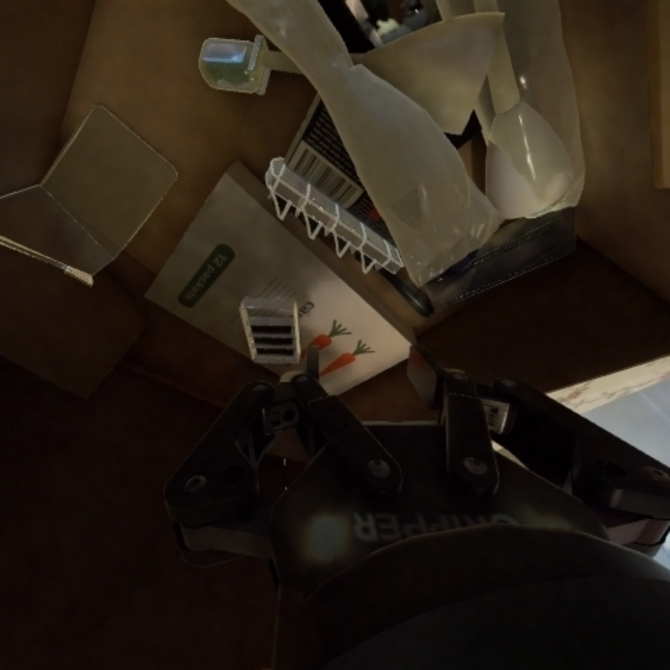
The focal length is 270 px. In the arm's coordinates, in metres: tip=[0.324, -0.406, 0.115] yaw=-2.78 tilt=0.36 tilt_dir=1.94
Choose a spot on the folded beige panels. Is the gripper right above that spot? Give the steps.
Folded beige panels: at (44, 225)
Going straight down, the gripper lands at: (354, 315)
Offset right in the image ~ -0.194 m
Offset up in the image ~ 0.066 m
Image right, in the arm's axes = (cos(yaw), sin(yaw)) = (cos(-2.78), sin(-2.78)) = (-0.935, -0.354)
Image up, in the arm's axes = (-sin(yaw), cos(yaw)) = (0.354, -0.935)
Move = offset right * image right + offset up * image up = -0.194 * (-0.935, -0.354) + 0.066 * (0.354, -0.935) = (0.205, 0.007) m
Target = tip + move = (0.324, -0.406) + (0.205, 0.007) = (0.529, -0.399) m
Length of the move = sqrt(0.205**2 + 0.007**2) = 0.205 m
Lined up (within 0.02 m)? 0.205 >= 0.02, so no
